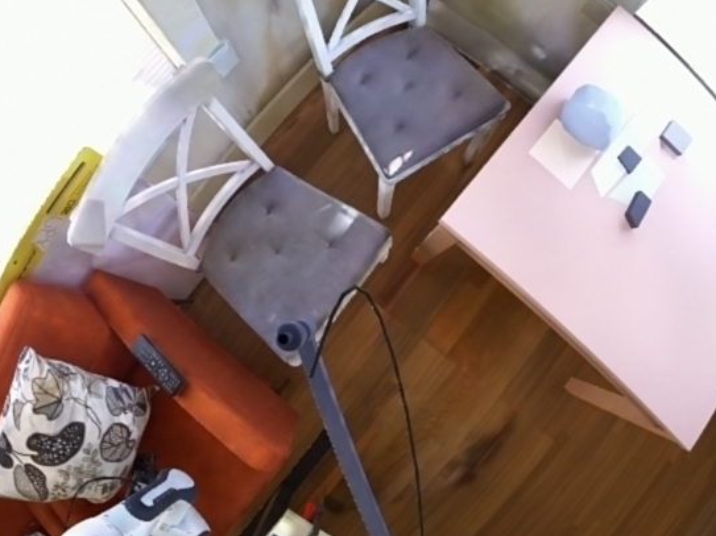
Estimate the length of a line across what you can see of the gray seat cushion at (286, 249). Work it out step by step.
Physical size: about 39.0 cm
Edges: (238, 313), (328, 195)
Apparent size = sqrt((328 - 238)^2 + (313 - 195)^2) = 148 px
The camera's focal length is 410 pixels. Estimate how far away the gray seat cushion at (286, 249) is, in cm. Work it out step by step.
Depth = focal length * physical size / apparent size = 410 * 39.0 / 148 = 108.0 cm
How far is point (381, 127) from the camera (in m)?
1.038
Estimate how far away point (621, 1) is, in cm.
82.8
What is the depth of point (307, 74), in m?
1.398
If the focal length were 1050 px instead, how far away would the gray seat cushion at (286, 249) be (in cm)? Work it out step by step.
Depth = focal length * physical size / apparent size = 1050 * 39.0 / 148 = 276.7 cm
